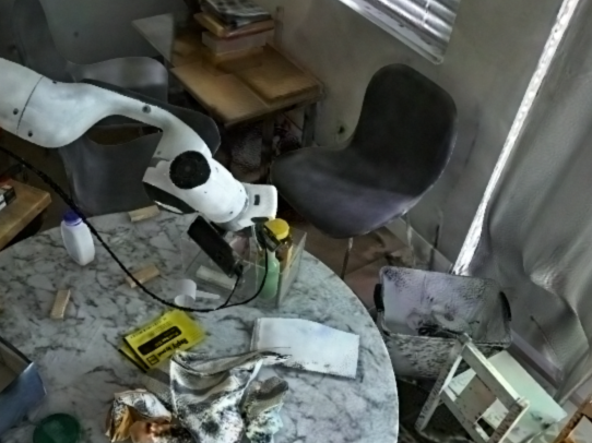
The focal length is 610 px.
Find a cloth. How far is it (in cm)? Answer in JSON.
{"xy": [196, 399], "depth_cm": 116.6}
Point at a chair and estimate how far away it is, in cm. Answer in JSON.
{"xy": [395, 119], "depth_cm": 220.6}
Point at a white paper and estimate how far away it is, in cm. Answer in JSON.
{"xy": [330, 347], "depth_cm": 133.3}
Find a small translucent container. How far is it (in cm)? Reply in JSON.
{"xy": [186, 286], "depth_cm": 137.4}
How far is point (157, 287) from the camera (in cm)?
142.4
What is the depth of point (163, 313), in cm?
137.5
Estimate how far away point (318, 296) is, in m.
1.45
